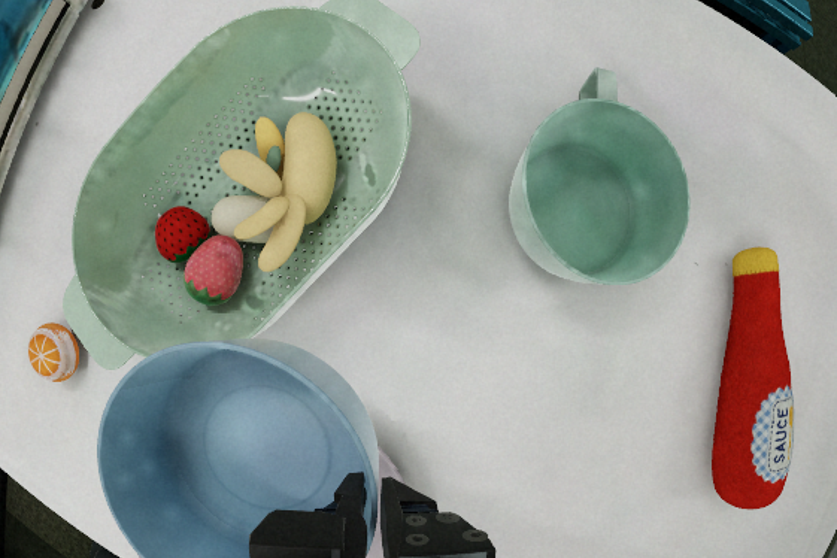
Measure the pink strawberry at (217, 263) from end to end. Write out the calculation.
Actual size ≈ 5.6 cm
Endpoints: (198, 302), (231, 237)
Size in pixels = √((231 − 198)² + (302 − 237)²) = 73 px
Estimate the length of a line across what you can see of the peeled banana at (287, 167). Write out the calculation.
Actual size ≈ 11.2 cm
Endpoints: (228, 237), (325, 124)
Size in pixels = √((325 − 228)² + (237 − 124)²) = 149 px
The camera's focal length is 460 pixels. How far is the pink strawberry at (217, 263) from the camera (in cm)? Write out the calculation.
Distance from the camera = focal length × actual size / size in pixels = 460 × 5.6 / 73 = 35.3 cm
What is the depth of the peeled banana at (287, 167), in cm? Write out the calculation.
Distance from the camera = focal length × actual size / size in pixels = 460 × 11.2 / 149 = 34.6 cm
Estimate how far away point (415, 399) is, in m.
0.35
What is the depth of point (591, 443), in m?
0.33
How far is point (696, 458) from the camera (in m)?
0.31
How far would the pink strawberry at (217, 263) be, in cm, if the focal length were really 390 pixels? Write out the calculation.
Distance from the camera = focal length × actual size / size in pixels = 390 × 5.6 / 73 = 29.9 cm
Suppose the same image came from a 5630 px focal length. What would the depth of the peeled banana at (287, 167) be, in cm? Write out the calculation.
Distance from the camera = focal length × actual size / size in pixels = 5630 × 11.2 / 149 = 423.2 cm
